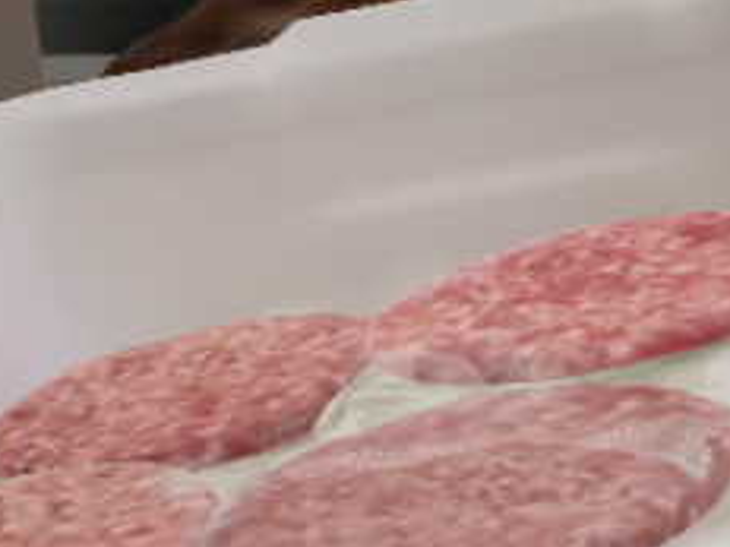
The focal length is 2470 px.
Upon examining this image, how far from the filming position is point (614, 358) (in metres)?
0.722

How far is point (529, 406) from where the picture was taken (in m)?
0.689

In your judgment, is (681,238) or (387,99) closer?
(681,238)

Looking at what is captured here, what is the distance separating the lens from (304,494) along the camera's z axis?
666mm

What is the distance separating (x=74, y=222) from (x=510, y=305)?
225 mm

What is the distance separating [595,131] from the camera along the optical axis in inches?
34.37

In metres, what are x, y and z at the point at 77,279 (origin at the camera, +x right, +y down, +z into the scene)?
(-0.108, 0.002, 0.940)

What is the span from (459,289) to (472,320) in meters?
0.041

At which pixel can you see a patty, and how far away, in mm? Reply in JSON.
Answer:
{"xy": [557, 460], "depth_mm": 644}

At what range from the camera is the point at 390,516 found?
63.5 centimetres

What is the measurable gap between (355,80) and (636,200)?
11.3 cm

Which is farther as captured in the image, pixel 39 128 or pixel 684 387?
pixel 39 128

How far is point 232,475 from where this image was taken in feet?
2.449

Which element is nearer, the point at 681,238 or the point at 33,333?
the point at 681,238

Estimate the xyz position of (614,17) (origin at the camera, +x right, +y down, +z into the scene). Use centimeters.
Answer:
(8.8, -9.0, 86.8)

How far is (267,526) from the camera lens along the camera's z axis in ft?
2.134

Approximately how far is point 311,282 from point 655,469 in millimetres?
314

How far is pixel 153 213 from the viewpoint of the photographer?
930 millimetres
